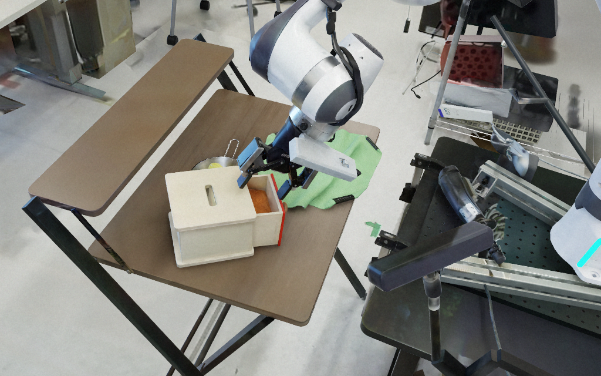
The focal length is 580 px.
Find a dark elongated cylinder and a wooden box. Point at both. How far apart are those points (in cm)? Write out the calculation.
Dark elongated cylinder: pixel (464, 203), depth ≈ 112.8 cm
Wooden box: pixel (212, 222), depth ≈ 103.4 cm
Offset across the image ≈ 48.0 cm
Depth offset = 112.8 − 103.4 = 9.4 cm
Straight-line distance = √(offset across the image² + depth offset²) = √(48.0² + 9.4²) = 48.9 cm
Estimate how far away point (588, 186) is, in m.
0.98
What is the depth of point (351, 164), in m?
1.00
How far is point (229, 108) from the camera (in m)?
1.49
